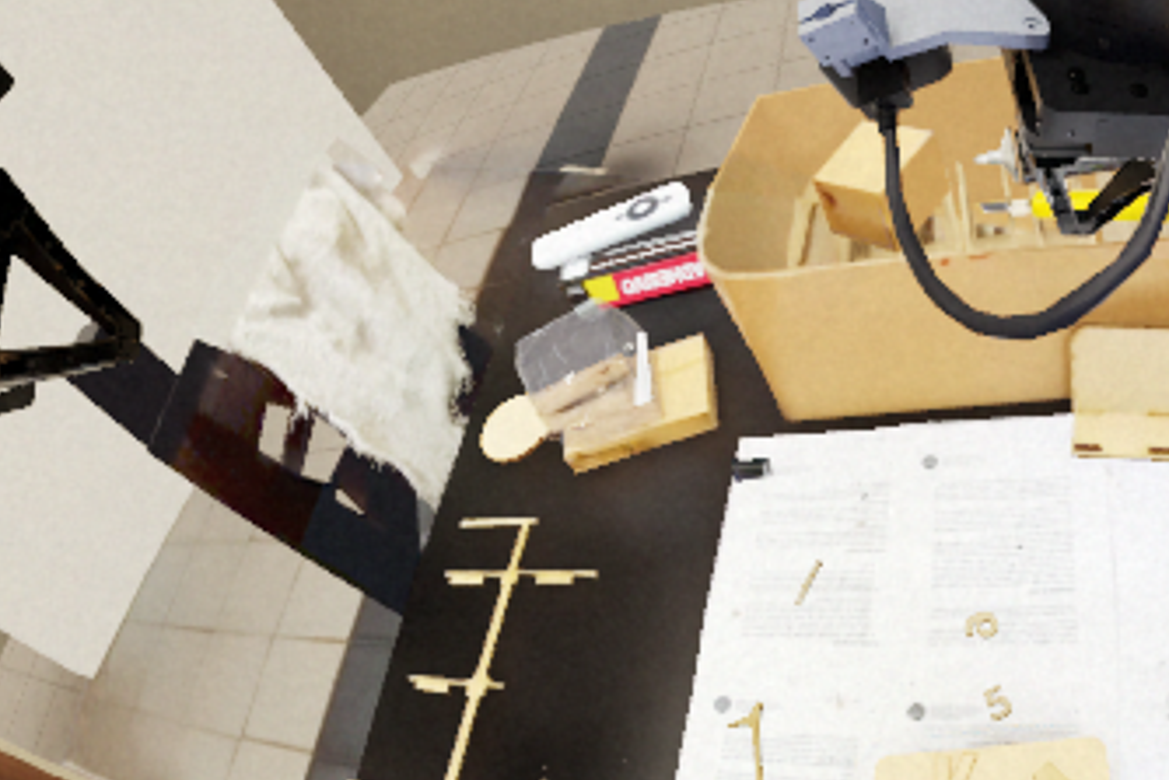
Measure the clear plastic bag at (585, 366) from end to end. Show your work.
Physical span ≈ 7.8 cm
Opposite edges: (568, 314), (608, 433)
Span in the image = √((608 − 568)² + (433 − 314)²) = 126 px
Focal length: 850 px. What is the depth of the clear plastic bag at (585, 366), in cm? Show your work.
Depth = focal length × physical span / span in the image = 850 × 7.8 / 126 = 52.6 cm
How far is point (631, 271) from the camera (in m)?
0.585
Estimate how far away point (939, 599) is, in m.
0.398
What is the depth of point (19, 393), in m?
0.276
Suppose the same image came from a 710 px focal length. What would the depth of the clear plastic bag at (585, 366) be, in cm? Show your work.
Depth = focal length × physical span / span in the image = 710 × 7.8 / 126 = 44.0 cm
